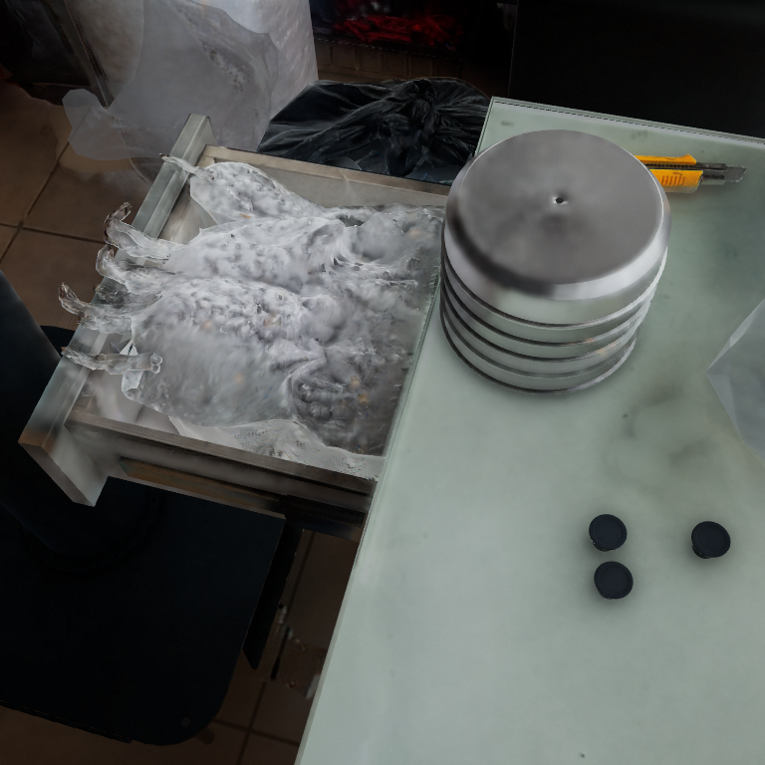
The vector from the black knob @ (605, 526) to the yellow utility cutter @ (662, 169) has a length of 328 millimeters.
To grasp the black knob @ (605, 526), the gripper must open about 25 millimeters.
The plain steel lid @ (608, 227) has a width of 147 millimeters.
